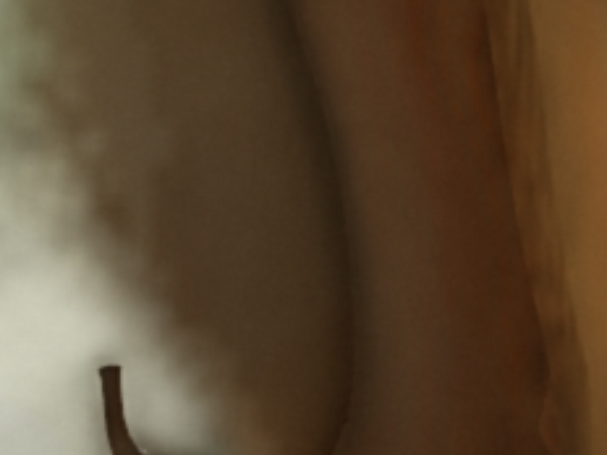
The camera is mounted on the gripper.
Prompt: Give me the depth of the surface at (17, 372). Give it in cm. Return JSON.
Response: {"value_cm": 17.2}

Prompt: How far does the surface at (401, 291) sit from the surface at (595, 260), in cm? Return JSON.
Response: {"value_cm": 8.1}

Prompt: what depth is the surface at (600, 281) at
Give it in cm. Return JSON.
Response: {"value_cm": 8.1}

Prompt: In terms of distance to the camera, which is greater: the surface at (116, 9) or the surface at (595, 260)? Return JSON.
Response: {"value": "surface at (116, 9)"}

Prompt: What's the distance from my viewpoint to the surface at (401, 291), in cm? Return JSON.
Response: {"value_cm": 16.0}

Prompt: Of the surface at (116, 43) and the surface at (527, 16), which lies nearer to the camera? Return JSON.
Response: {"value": "surface at (527, 16)"}

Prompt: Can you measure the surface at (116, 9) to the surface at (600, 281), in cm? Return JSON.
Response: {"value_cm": 10.9}

